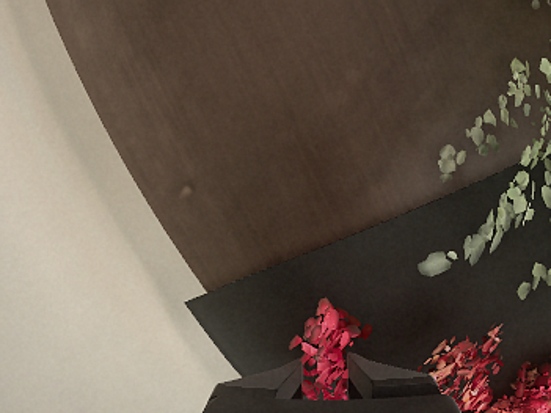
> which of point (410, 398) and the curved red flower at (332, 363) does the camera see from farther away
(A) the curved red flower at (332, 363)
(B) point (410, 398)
(A)
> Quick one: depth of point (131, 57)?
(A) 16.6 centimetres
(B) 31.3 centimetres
(A)
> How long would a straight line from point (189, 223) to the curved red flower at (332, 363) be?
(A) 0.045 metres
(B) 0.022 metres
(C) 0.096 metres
(C)
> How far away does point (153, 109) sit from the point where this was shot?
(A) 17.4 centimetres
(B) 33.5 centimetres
(A)
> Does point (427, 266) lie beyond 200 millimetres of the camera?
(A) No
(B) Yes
(A)
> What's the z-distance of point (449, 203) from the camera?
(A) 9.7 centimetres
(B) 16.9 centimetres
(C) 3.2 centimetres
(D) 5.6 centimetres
(B)
